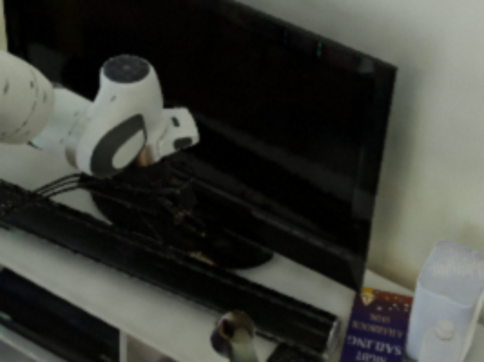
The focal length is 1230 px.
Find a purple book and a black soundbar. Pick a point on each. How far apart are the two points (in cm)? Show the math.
Purple book: pixel (370, 353), depth ≈ 211.3 cm
Black soundbar: pixel (196, 279), depth ≈ 215.8 cm
Difference across the image ≈ 32.5 cm
Depth difference = 215.8 - 211.3 = 4.5 cm
Total distance = sqrt(difference across the image^2 + depth difference^2) = sqrt(32.5^2 + 4.5^2) = 32.8 cm
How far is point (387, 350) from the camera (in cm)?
212.2
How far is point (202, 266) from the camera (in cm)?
216.0
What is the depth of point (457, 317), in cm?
202.3
